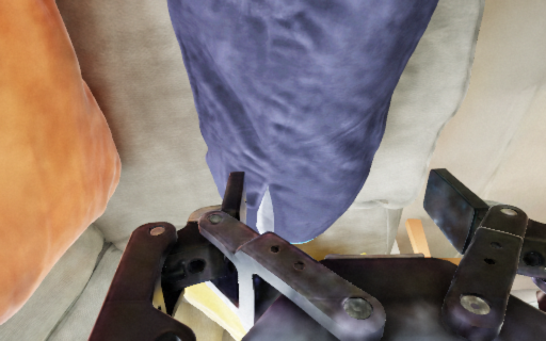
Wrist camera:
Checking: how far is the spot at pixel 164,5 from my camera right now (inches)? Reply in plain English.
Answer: Approximately 12.2 inches.
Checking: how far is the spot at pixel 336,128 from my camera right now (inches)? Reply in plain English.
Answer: Approximately 10.1 inches.
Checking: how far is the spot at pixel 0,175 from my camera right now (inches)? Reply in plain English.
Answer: Approximately 9.2 inches.
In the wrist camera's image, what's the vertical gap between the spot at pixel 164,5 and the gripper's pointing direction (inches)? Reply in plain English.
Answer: You need 3.2 inches up.
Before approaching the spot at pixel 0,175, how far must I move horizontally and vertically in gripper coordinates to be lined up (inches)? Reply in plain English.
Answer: The gripper should go 8.5 inches left and 1.0 inches down.
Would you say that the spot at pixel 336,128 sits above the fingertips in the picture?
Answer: Yes.
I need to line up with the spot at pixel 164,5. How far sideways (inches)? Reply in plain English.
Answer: 4.9 inches left, more or less.
